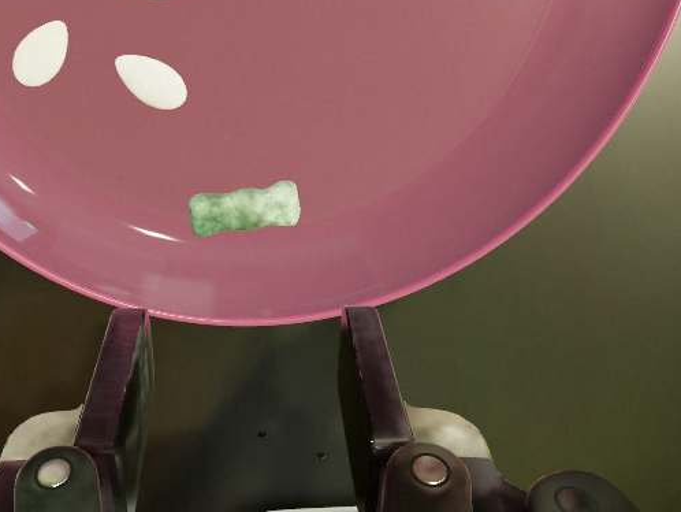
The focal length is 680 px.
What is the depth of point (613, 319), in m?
0.213
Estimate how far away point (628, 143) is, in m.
0.184
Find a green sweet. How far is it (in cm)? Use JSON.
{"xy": [285, 203], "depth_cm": 18.1}
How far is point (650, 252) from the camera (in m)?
0.201
